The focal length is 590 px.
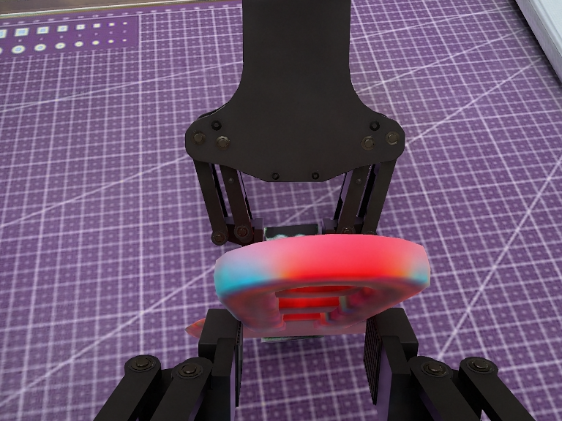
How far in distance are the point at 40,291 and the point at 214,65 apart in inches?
7.01

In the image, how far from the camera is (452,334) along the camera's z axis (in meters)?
0.263

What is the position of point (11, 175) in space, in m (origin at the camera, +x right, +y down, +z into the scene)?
(-0.146, -0.019, 0.318)

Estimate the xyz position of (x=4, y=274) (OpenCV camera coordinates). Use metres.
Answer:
(-0.133, 0.031, 0.281)

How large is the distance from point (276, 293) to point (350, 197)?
0.144 m

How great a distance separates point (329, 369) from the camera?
0.253 metres

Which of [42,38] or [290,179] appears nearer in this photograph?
[290,179]

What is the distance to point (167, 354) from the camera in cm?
25.7

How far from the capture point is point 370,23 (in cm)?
40.2

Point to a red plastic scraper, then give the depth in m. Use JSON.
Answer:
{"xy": [339, 275], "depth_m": 0.085}

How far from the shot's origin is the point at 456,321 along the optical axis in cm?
26.7

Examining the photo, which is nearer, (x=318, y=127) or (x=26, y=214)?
(x=318, y=127)

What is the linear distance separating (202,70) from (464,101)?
16.3cm

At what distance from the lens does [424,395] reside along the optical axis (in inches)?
4.50

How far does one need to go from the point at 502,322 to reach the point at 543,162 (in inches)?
4.21

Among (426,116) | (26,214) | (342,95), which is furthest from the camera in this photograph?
(426,116)

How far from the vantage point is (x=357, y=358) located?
25.6cm

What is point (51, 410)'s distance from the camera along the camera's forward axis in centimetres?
24.2
